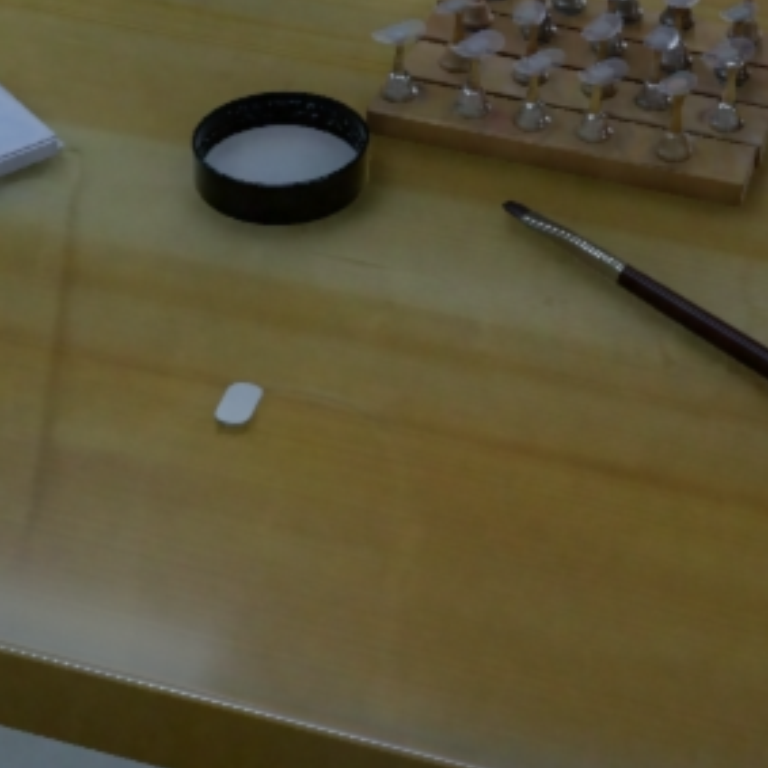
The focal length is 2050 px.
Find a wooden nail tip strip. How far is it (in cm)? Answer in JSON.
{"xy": [723, 164], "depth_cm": 58.6}
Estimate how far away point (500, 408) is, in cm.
50.2
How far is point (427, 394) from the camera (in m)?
0.50
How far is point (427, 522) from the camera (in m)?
0.47
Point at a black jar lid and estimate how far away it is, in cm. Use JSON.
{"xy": [321, 139], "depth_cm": 58.9}
